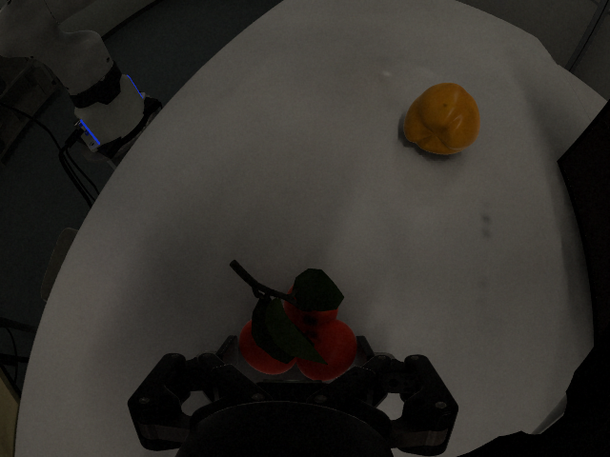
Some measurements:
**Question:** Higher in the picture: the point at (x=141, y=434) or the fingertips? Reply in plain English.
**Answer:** In the picture, the fingertips appear higher than the point at (x=141, y=434).

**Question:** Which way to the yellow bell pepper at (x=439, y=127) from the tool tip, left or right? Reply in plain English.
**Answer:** Relative to my fingers, the yellow bell pepper at (x=439, y=127) is on my right.

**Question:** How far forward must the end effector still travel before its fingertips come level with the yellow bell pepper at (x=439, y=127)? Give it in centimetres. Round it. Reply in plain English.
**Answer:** Measured along the approach axis, the fingertips are short of the yellow bell pepper at (x=439, y=127) by 3 centimetres.

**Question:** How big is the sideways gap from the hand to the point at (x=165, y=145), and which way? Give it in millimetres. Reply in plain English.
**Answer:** The horizontal offset in the image from the tool tip to the point at (x=165, y=145) is 164 millimetres to the left.

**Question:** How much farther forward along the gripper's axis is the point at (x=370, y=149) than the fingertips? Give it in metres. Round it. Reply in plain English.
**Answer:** In the gripper's forward direction, the gap from the tips to the point at (x=370, y=149) measures 0.08 metres.

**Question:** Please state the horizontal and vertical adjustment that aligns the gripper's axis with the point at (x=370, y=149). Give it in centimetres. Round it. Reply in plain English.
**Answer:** The alignment correction needed for the point at (x=370, y=149) in the gripper's frame is 8 centimetres to the right and 17 centimetres up.

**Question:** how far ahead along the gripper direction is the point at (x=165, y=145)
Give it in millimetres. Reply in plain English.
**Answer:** For the fingertips to be even with the point at (x=165, y=145), the arm must advance 94 millimetres.

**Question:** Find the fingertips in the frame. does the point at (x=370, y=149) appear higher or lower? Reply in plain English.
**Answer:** In the frame, the point at (x=370, y=149) appears higher than the fingertips.

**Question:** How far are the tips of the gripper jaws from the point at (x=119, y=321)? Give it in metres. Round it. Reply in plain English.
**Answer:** The point at (x=119, y=321) lies roughly 0.17 metres from the fingertips.

